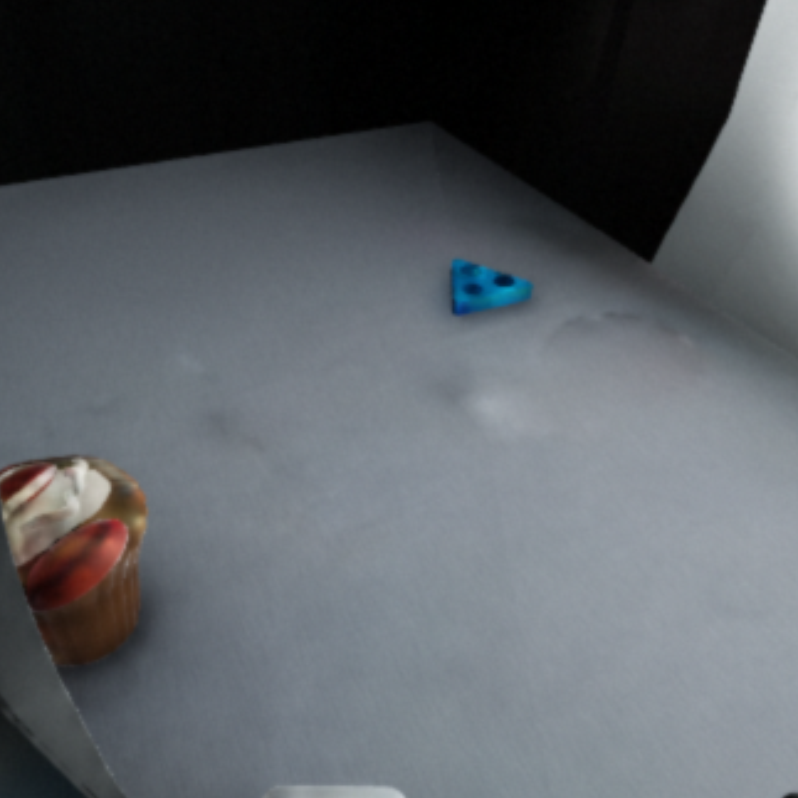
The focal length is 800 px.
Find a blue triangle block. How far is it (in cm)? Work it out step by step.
Pixel: (510, 290)
Endpoints: (452, 287), (533, 287)
Apparent size = 533 - 452 = 81 px
True size ~ 4.7 cm
Distance = focal length * true size / apparent size = 800 * 4.7 / 81 = 46.4 cm
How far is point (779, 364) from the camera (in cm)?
42.7
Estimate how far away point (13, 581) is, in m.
0.152
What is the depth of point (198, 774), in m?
0.254
